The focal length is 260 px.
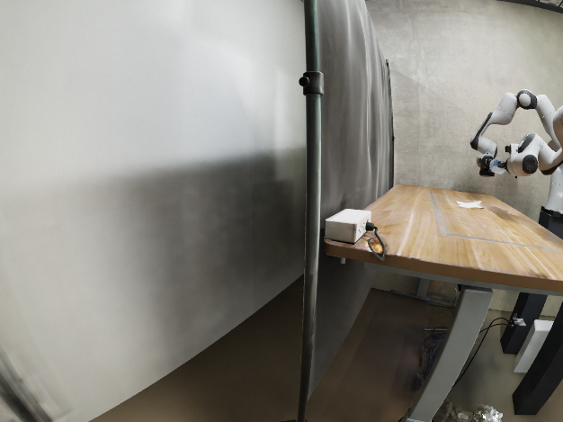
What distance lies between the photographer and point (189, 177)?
1.10m

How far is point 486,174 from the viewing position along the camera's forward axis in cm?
111.4

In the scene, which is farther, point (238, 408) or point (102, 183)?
point (238, 408)

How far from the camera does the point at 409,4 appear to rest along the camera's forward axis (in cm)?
140.3

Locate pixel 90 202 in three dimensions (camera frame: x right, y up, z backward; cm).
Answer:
(-65.3, 2.7, -72.0)

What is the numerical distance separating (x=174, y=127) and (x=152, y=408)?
1.25 meters

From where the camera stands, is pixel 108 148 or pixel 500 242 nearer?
pixel 500 242

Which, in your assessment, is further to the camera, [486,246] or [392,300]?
[392,300]

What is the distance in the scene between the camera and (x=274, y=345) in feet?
4.45

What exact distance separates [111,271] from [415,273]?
0.97 meters

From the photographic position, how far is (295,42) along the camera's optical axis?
1701mm

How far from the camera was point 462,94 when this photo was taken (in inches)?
54.69

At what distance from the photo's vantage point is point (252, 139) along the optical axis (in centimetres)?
144.6

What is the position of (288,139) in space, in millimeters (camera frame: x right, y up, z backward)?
(48, 503, -1789)

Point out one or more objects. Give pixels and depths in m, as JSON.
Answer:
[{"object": "white power strip box", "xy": [344, 222], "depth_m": 0.525}]

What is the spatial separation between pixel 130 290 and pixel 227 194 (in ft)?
2.23

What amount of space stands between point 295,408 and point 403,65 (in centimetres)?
223.1

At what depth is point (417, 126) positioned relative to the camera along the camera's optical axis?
1.62m
